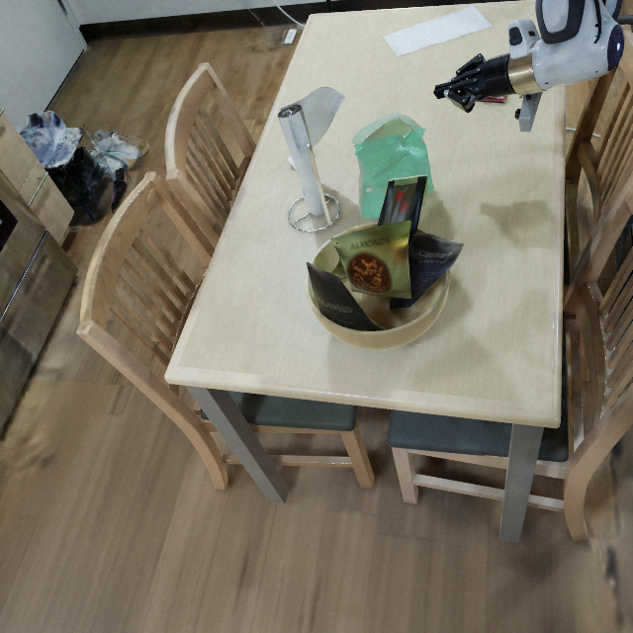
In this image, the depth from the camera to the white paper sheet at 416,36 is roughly six feet.
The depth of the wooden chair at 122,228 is five feet.
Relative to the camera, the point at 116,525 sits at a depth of six feet.
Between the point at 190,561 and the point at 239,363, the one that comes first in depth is the point at 239,363.
